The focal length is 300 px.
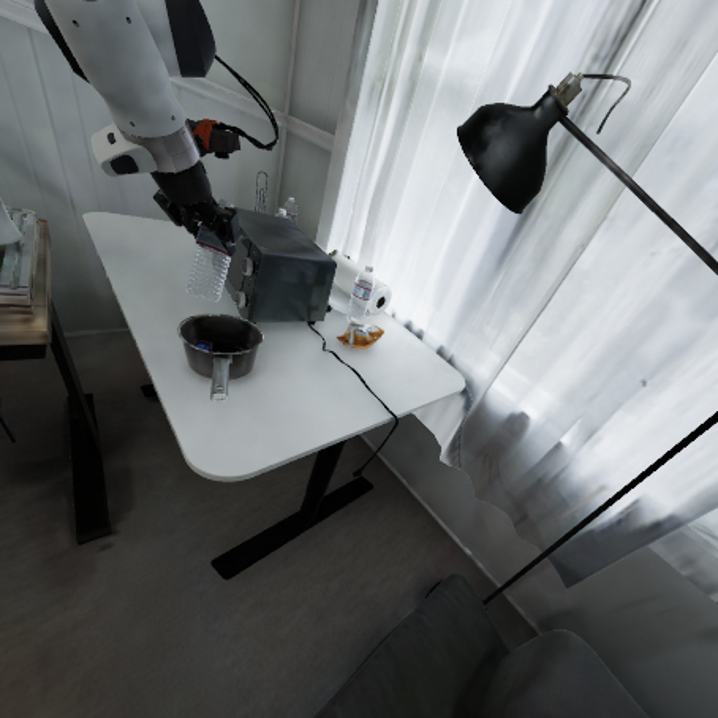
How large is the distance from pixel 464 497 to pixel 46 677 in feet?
4.236

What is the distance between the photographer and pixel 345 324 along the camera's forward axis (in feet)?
3.399

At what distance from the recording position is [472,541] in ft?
3.827

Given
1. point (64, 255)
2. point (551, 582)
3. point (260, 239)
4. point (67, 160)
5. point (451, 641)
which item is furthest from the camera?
point (64, 255)

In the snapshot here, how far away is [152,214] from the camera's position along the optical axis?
1668 mm

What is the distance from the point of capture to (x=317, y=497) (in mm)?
1047

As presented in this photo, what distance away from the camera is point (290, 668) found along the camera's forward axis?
81.1cm

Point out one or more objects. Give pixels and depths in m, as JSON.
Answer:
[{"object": "black lamp", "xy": [517, 171], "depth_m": 0.523}, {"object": "silver saucepan", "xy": [217, 328], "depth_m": 0.744}]

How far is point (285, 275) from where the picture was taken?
818 mm

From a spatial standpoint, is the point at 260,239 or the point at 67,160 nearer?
the point at 260,239

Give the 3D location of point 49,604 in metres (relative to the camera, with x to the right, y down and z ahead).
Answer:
(-0.808, 0.685, 0.864)

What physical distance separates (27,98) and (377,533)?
202.9cm

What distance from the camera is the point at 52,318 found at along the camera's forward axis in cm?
91.4

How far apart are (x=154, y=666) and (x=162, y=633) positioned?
0.070 m

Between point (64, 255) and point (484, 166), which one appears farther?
point (64, 255)

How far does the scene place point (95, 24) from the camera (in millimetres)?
385

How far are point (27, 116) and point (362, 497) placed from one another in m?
1.891

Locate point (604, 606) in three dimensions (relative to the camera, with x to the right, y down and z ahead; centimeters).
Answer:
(83.3, 83.2, 79.2)
